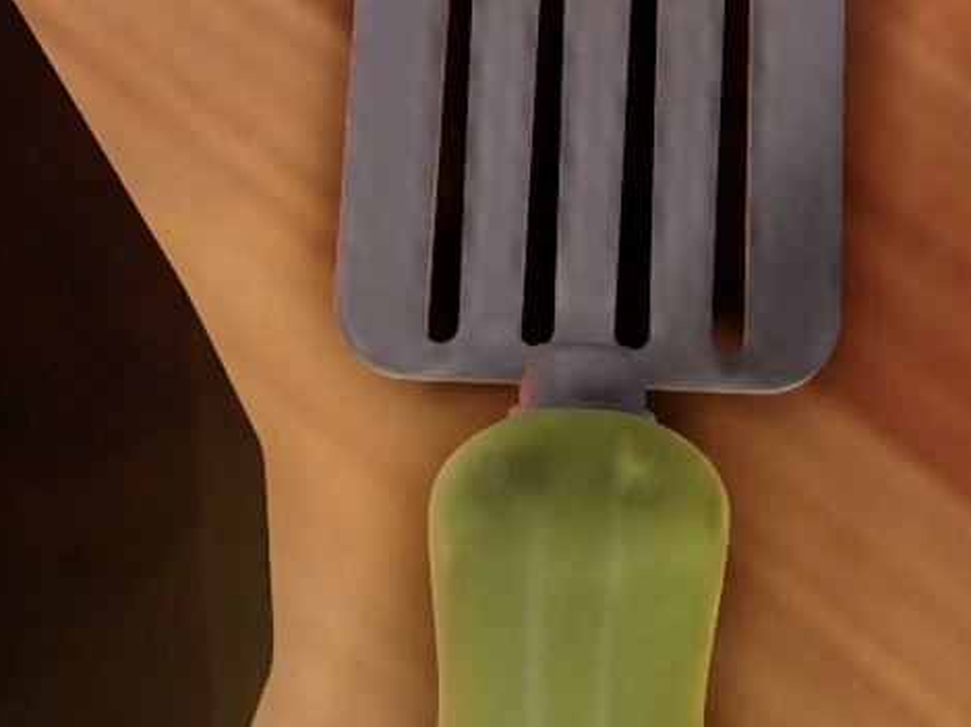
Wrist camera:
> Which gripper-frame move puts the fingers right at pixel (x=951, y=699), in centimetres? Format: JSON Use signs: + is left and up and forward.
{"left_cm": -1.9, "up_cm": -2.3, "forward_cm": 2.5}
